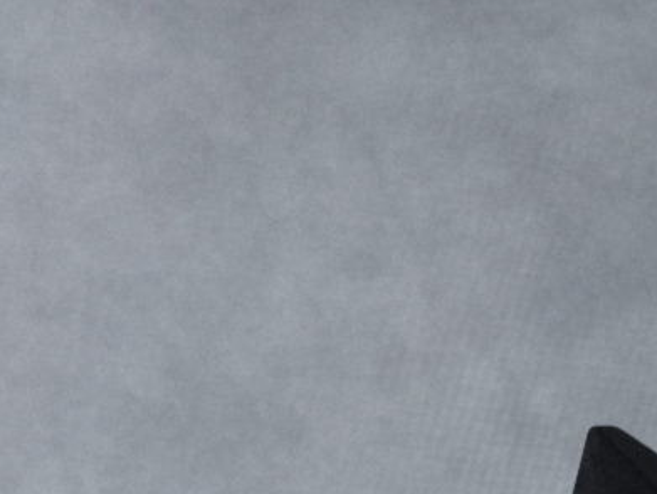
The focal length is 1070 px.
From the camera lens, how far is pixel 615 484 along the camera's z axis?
0.349ft

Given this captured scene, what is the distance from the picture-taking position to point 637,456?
4.13 inches

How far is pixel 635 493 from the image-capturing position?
10.1 centimetres

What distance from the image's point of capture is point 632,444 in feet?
0.355
